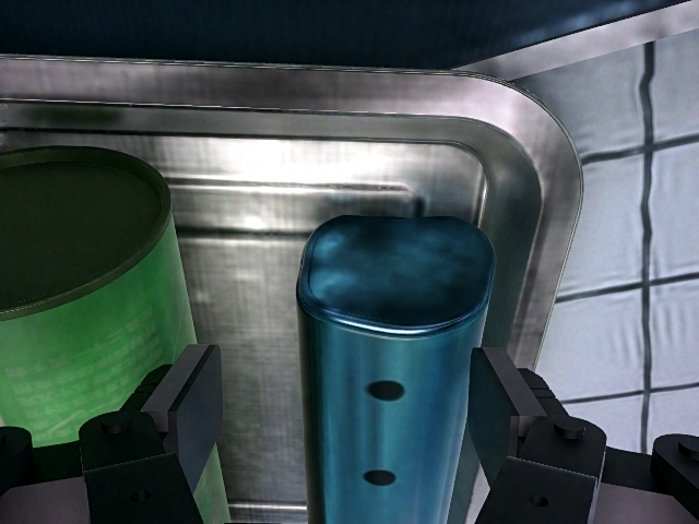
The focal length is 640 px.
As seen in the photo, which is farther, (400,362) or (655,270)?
(655,270)

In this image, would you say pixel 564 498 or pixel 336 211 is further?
pixel 336 211

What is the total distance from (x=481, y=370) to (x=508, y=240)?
0.158 feet

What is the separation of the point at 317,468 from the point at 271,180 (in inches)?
3.35

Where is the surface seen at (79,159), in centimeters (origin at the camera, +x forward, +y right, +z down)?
(17.2, -7.2, -2.7)

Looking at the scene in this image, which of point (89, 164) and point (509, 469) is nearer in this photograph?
point (509, 469)

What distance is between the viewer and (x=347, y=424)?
0.559ft

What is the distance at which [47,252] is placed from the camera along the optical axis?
0.463ft

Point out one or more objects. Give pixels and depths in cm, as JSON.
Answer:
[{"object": "dark teal block", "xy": [382, 361], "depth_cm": 15.2}]

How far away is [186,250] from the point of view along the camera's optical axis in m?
0.192

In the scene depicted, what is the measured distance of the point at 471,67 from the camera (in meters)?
0.159

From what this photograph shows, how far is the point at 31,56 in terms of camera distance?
14.2cm

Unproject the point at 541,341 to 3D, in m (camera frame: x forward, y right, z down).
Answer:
(0.191, 0.057, 0.023)

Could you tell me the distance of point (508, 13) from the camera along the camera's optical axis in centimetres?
15.3

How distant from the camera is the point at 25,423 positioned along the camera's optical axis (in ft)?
0.457

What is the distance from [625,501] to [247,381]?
14.8 centimetres

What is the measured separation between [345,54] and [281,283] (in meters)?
0.073

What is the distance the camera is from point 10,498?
100mm
